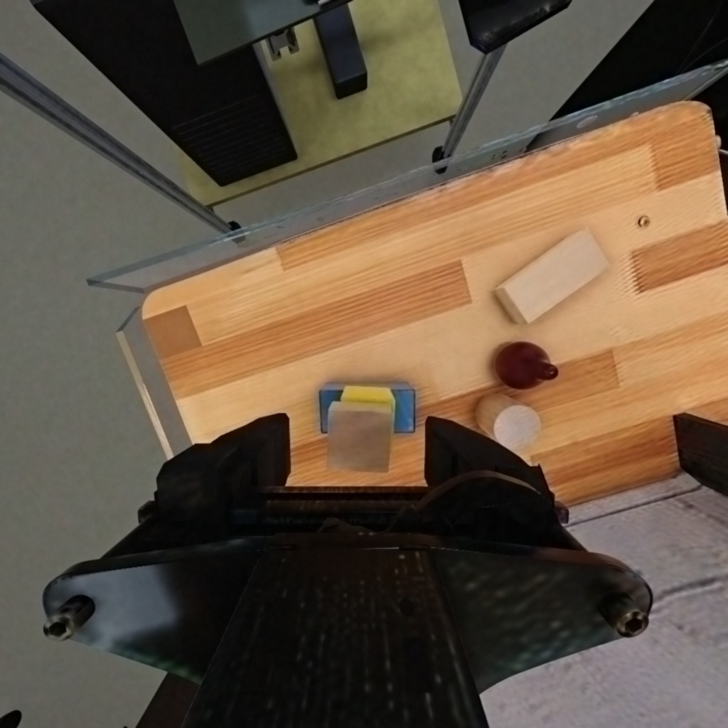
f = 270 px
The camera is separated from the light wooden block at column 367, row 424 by 12.5 centimetres.
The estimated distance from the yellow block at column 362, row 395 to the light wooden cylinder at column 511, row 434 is 9.9 centimetres.
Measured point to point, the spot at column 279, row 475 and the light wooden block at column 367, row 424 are 4.5 centimetres apart.
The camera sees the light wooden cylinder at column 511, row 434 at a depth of 16.9 centimetres.
